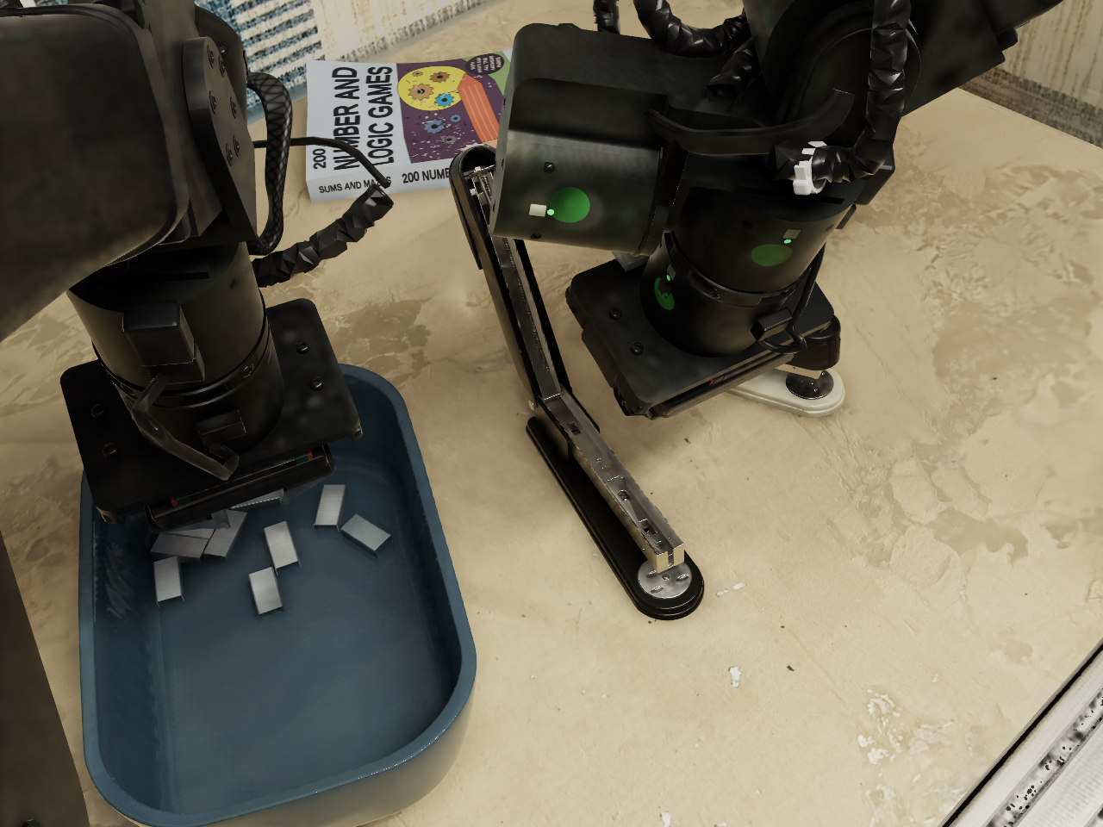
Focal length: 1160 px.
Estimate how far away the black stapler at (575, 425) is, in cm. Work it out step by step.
Real size ~ 26.8 cm
Edges: (449, 166), (670, 620)
Size in pixels = sqrt((670 - 449)**2 + (620 - 166)**2) = 505 px
Depth = focal length * real size / size in pixels = 1160 * 26.8 / 505 = 61.6 cm
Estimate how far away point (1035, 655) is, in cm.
55.4
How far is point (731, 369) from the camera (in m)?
0.491
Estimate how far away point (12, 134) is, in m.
0.198
